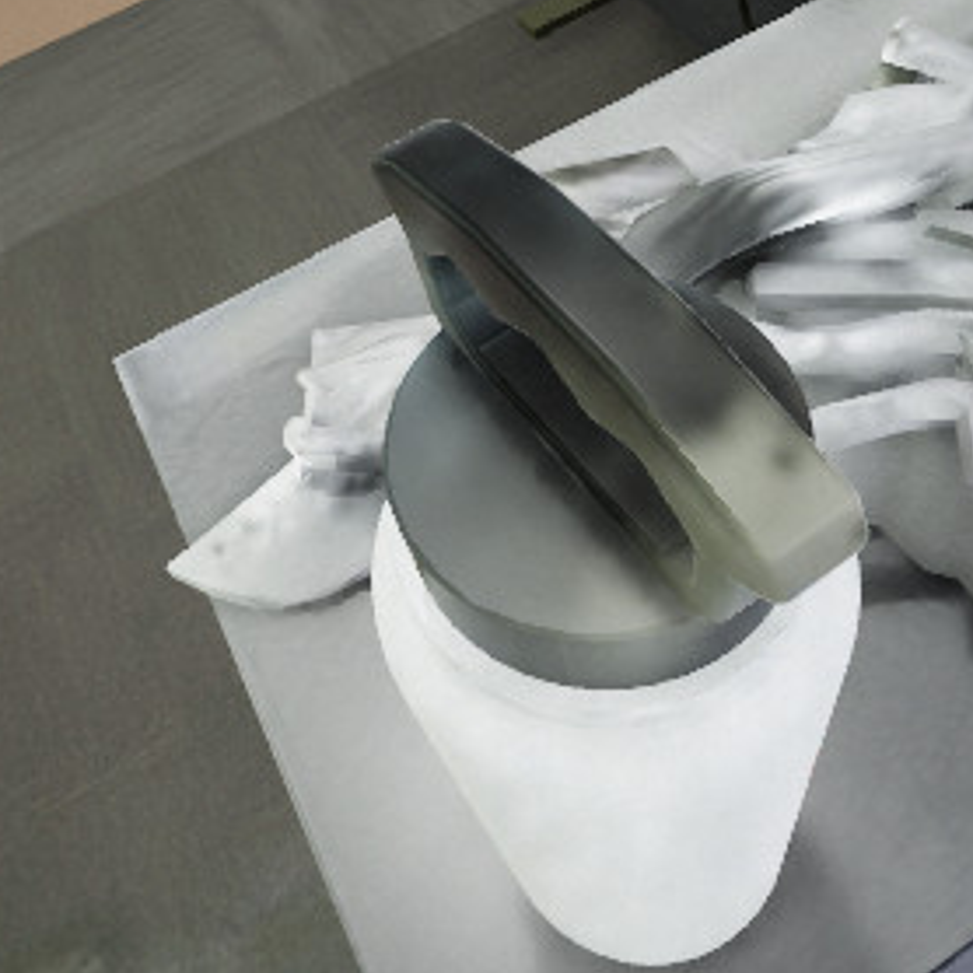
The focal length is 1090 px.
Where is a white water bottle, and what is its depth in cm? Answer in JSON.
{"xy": [701, 778], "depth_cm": 17.4}
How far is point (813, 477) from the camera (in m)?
0.118
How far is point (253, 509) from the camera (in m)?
0.437
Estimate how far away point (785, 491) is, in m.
0.117
